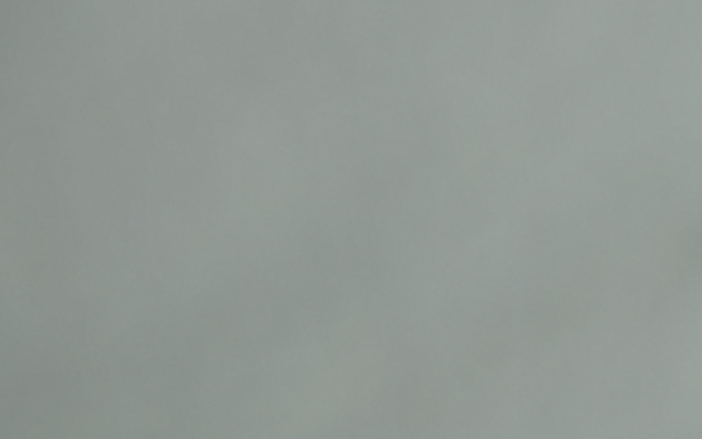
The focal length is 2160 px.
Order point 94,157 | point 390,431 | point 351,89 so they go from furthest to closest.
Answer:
point 390,431 > point 351,89 > point 94,157

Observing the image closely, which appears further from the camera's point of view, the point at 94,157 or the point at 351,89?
the point at 351,89

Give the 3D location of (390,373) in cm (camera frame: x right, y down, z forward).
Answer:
(0.9, 3.4, 48.2)

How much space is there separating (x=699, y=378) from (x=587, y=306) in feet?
0.176

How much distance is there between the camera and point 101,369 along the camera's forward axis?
0.431 m

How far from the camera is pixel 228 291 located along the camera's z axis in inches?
17.45

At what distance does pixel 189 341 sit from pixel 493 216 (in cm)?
8.0

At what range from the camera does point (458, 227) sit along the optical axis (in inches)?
18.78

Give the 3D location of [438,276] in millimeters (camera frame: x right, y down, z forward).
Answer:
(19, 13, 479)

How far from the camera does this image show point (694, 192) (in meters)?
0.522

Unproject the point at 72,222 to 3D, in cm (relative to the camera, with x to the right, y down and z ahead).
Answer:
(-5.3, 0.1, 41.3)

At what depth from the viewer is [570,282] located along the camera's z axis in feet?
1.664

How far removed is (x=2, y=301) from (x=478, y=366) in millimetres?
132

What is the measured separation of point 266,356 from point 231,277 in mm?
23

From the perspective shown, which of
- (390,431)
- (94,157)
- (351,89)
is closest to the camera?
(94,157)

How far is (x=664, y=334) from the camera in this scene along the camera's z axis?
0.536 m

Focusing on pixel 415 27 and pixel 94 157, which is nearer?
pixel 94 157

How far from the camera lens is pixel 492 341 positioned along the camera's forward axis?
1.635 feet

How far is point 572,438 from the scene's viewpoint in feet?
1.739

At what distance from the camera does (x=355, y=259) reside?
462 mm

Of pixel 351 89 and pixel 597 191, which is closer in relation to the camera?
pixel 351 89

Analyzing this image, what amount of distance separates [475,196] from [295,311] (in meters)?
0.050
